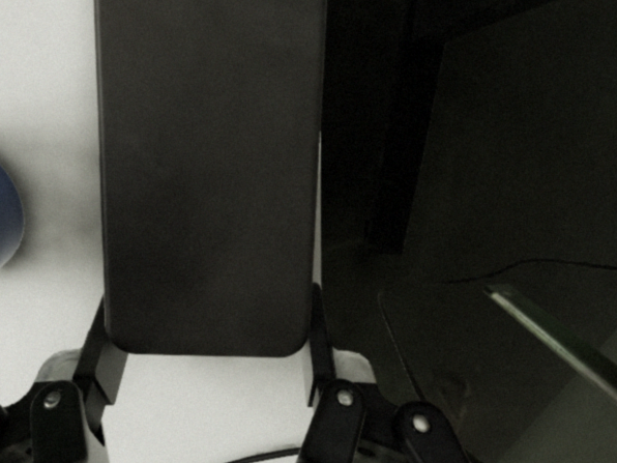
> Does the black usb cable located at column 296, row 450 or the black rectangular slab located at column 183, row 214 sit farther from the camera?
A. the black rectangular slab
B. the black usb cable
B
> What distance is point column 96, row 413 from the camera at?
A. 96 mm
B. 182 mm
A
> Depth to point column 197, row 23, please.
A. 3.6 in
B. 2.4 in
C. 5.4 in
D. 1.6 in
A
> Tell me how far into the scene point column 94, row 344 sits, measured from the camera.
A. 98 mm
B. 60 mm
A
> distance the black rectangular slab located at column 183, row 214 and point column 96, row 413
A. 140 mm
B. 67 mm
B
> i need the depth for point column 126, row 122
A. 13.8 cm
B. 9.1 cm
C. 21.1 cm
B
